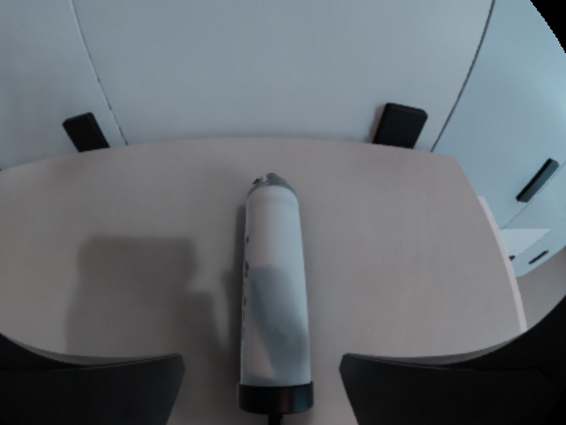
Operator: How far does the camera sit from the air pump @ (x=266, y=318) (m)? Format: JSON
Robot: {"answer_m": 0.102}
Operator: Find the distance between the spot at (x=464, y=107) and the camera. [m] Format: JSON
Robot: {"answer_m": 0.207}
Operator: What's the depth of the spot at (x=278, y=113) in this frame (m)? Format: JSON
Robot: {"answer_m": 0.232}
